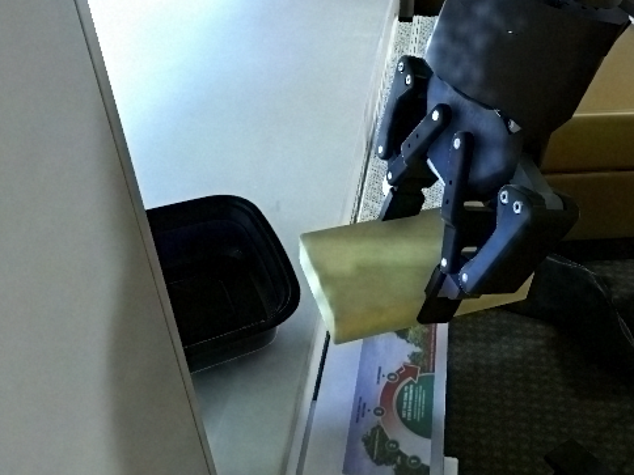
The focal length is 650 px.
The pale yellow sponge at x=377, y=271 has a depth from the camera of 34.4 centimeters.
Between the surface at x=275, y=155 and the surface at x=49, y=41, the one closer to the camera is the surface at x=49, y=41.
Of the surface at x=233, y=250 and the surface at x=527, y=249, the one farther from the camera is the surface at x=233, y=250.
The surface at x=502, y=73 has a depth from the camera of 25.8 centimeters.
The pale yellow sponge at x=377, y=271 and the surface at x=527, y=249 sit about 9.2 centimeters from each other.
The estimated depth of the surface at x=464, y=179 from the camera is 29.6 centimeters.
